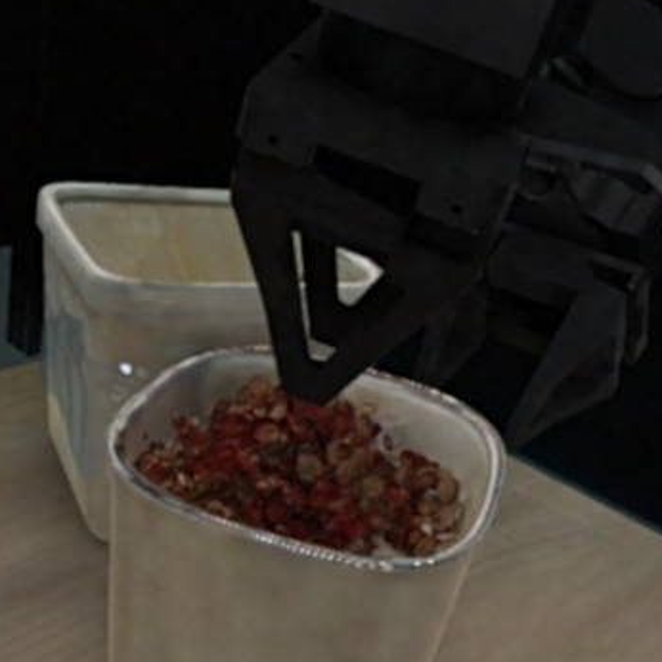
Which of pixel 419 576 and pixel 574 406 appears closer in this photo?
pixel 419 576

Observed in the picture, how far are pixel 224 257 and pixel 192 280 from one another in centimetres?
2.4

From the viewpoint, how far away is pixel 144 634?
1.273 feet

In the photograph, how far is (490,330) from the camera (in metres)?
0.58

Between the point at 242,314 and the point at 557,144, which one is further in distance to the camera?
the point at 242,314

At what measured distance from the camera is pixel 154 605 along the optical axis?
0.38m

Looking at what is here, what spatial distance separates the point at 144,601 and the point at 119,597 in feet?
0.06

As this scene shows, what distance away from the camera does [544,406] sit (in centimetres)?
52.5

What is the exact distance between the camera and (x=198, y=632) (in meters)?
0.38

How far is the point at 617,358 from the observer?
1.732 feet

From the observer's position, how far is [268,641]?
0.37 meters

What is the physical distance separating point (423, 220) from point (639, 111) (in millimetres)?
347

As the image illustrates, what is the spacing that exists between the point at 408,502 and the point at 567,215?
17.8 centimetres

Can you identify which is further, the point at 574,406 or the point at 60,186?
the point at 60,186

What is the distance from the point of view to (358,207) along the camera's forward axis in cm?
26.1

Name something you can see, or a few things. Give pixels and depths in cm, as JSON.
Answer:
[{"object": "small cream bin", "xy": [211, 615], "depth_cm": 37.0}, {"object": "cream square bin", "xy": [136, 330], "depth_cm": 48.6}]

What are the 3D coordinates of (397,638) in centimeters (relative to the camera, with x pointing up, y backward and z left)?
(-10.7, -37.1, -2.3)

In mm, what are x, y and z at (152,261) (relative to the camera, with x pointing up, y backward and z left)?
(42, -632, 107)
